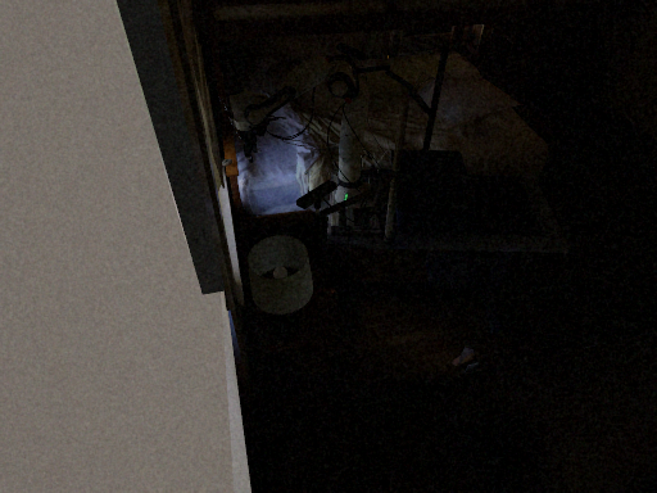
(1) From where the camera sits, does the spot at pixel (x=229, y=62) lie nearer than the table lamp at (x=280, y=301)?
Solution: No.
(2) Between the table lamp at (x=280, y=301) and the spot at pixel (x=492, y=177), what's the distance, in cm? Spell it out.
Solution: One hundred fifty-one centimetres.
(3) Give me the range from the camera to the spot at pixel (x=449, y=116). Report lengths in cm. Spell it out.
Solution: Two hundred ninety-eight centimetres.
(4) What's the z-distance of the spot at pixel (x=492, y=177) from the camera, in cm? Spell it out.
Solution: Two hundred fifty-seven centimetres.
